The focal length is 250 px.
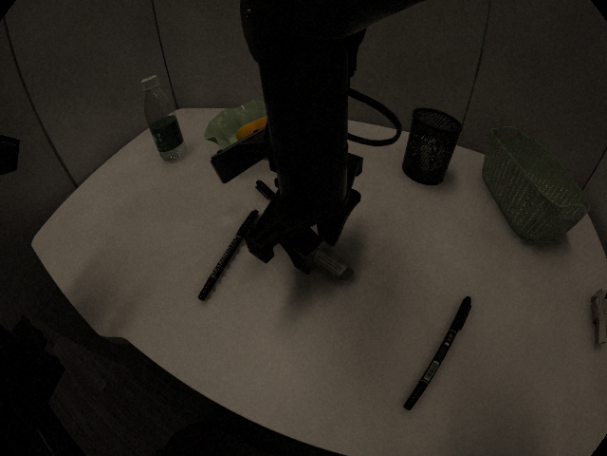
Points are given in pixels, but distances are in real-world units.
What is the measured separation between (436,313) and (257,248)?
203mm

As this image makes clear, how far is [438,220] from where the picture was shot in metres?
0.326

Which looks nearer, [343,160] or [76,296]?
[343,160]

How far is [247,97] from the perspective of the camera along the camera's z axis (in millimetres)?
586

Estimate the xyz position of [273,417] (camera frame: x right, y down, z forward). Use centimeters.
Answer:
(-2.7, 16.9, 18.1)

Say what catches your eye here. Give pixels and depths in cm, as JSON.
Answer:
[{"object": "clear water bottle", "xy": [171, 134], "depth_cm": 41.9}, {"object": "green basket", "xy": [541, 219], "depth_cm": 24.2}, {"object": "black mesh pen holder", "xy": [410, 171], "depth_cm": 39.8}]

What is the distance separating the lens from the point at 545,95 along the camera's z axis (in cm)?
28.7

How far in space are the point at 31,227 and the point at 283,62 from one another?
707 millimetres

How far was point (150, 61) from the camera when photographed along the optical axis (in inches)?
20.37

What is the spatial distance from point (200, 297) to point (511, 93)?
0.634 metres

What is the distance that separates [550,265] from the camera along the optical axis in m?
0.256

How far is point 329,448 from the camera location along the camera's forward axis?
0.159 metres

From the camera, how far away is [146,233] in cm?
33.3

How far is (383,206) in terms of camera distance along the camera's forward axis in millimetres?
348

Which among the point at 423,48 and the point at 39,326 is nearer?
the point at 423,48

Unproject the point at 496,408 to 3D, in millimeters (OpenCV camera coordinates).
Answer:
(197, 183, 157)

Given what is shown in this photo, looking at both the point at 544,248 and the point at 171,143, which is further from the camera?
the point at 171,143

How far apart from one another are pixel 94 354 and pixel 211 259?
120.7 centimetres
